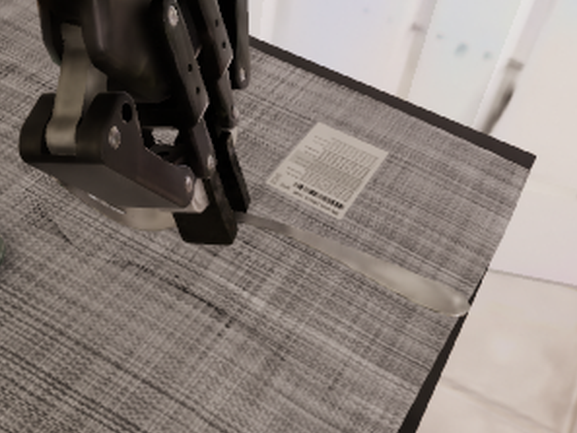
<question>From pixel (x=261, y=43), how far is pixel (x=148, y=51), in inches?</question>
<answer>10.7</answer>
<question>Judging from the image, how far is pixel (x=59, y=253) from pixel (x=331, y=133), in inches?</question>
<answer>6.5</answer>
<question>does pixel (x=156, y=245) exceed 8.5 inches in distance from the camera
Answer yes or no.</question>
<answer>yes</answer>
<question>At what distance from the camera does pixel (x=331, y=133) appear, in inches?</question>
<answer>17.8</answer>
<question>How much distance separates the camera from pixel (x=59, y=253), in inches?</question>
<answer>14.6</answer>
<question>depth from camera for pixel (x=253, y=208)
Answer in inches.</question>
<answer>16.0</answer>
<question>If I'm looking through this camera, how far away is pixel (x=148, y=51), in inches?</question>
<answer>9.5</answer>
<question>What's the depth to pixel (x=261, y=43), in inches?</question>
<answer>19.9</answer>
